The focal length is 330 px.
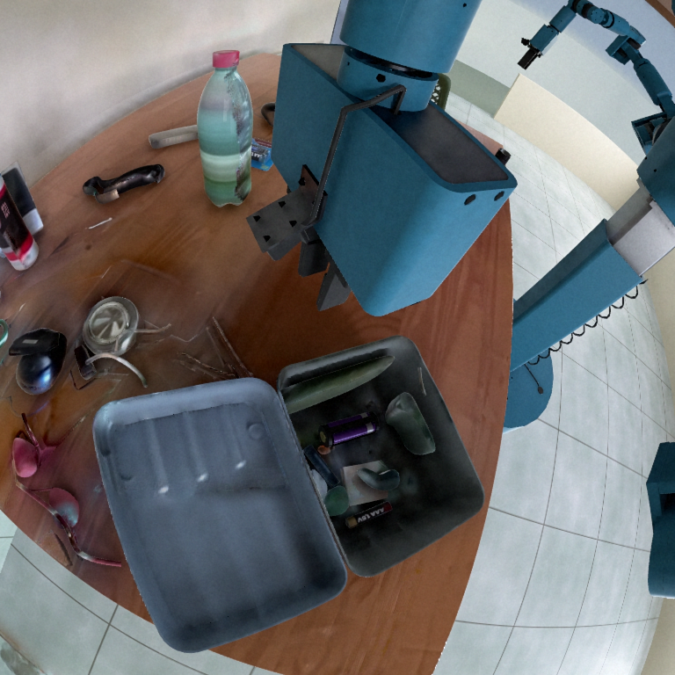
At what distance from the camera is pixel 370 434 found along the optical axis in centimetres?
31.7

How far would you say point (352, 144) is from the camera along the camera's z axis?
11.9 centimetres

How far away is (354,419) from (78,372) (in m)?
0.285

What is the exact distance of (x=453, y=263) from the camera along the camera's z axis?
0.146m

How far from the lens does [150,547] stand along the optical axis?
17.2cm

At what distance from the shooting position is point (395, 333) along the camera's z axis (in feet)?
1.251

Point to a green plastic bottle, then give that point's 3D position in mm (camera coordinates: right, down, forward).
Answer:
(220, 133), at (-131, -228, 308)

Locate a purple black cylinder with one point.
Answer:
(337,431)

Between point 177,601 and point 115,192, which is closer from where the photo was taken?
point 177,601

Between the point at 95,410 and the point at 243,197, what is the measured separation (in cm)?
31.5

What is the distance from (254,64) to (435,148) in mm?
955

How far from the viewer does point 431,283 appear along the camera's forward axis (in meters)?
0.156

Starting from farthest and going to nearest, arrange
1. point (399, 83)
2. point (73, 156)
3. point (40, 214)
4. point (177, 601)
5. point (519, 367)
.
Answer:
point (519, 367)
point (73, 156)
point (40, 214)
point (177, 601)
point (399, 83)

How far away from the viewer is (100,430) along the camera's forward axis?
185 millimetres

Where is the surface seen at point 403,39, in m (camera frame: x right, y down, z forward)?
(0.023, -0.102, 0.081)

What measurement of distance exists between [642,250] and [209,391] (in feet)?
2.748

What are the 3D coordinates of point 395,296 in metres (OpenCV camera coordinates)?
(0.026, -0.019, 0.149)

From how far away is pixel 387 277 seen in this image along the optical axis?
13.6 cm

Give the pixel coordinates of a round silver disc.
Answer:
(119,326)

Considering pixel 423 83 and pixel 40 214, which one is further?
pixel 40 214
